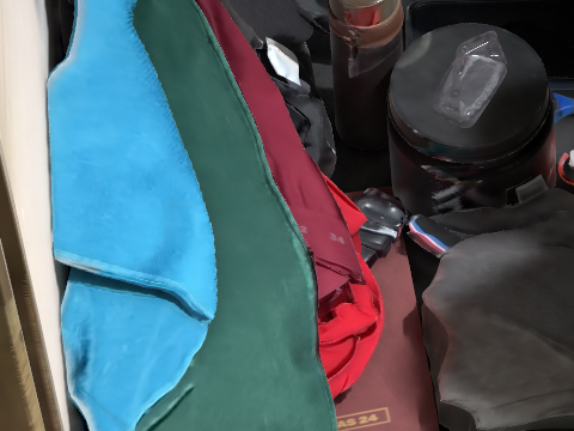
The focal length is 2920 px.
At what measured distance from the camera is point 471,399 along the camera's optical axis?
2.03m

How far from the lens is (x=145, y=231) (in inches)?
79.24

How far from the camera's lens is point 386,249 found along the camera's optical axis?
7.033 ft

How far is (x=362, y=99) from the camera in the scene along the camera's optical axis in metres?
2.19

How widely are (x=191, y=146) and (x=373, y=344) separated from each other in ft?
0.63

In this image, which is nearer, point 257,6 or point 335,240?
point 335,240

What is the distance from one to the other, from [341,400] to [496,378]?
12.1 cm

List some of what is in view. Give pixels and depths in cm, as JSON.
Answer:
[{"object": "light blue towel", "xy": [133, 178], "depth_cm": 203.4}, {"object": "small translucent bottle", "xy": [468, 90], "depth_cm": 209.8}]

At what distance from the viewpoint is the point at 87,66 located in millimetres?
2072

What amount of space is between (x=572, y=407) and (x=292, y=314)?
0.20m

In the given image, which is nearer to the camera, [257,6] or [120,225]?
[120,225]

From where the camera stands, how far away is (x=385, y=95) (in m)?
2.19

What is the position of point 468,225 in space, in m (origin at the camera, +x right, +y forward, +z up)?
(0.133, 2.142, -0.007)

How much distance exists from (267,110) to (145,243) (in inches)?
7.16

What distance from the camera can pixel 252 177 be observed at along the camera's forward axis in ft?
6.80

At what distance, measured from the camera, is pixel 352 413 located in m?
2.07

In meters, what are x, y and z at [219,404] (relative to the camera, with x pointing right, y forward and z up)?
(-0.046, 1.984, -0.128)
